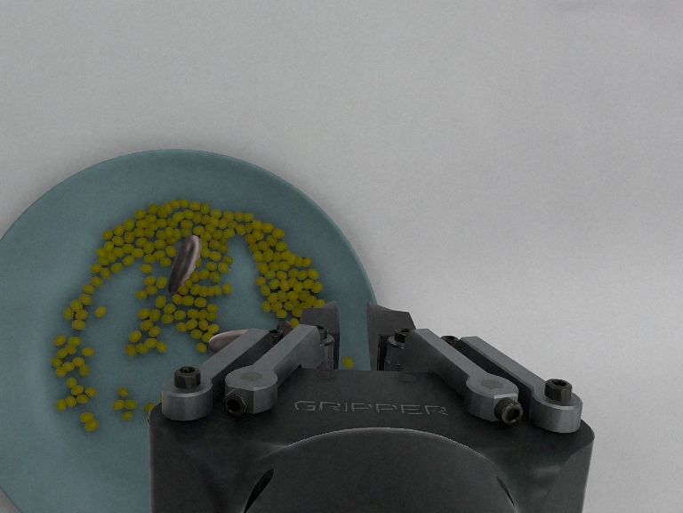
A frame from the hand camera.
What is the distance between the camera and the sunflower seed seen at (188, 245) (centimeters)? Reply in plain English. Answer: It's roughly 26.1 centimeters from the lens.
What is the distance between the camera and the spot at pixel (489, 270) (centimeters)? Reply in plain English. Answer: It's roughly 27.2 centimeters from the lens.
What is the distance between the camera and the spot at pixel (410, 163) (centimeters)? Reply in plain English. Answer: It's roughly 27.4 centimeters from the lens.
What is the distance between the camera and the spot at pixel (424, 115) (centimeters)? Reply in plain English. Answer: It's roughly 27.4 centimeters from the lens.
